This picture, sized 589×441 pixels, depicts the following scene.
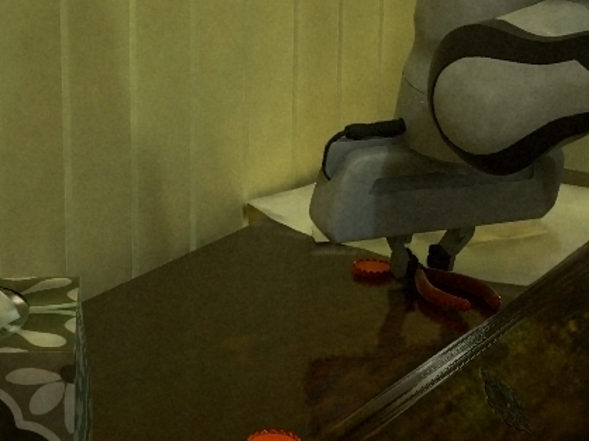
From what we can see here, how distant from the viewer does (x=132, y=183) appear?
4.278ft

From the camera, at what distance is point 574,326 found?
126.6cm

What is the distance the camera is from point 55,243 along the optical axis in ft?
4.02

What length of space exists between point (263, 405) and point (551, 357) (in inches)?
10.49

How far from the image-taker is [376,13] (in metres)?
1.62

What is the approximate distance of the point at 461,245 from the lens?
4.211 feet

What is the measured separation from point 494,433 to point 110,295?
0.31m

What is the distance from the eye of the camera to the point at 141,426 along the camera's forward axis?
101.7 cm

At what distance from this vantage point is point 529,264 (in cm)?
132.8

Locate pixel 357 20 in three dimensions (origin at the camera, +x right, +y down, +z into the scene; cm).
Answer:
(6.1, -19.2, 158.5)

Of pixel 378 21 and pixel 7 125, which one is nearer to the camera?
pixel 7 125

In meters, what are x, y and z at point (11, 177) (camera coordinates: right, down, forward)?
(-0.199, -0.030, 1.167)

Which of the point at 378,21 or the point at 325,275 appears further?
the point at 378,21

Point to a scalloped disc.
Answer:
(264, 440)

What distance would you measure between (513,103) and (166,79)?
376 mm

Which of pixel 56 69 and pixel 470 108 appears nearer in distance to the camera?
pixel 470 108

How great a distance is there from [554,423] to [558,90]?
10.71 inches

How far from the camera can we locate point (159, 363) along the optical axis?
111.4 cm
